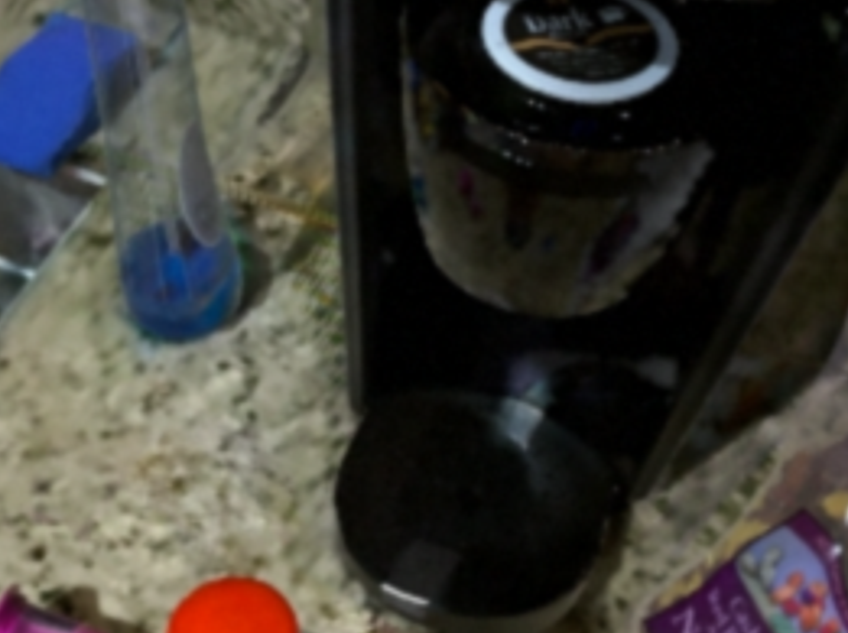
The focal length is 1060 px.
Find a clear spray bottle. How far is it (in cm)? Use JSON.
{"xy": [186, 228], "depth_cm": 49.8}
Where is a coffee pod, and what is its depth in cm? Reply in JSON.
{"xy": [570, 43], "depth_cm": 28.1}
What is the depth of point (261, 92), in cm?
67.3
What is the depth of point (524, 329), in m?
0.472
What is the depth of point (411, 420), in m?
0.497
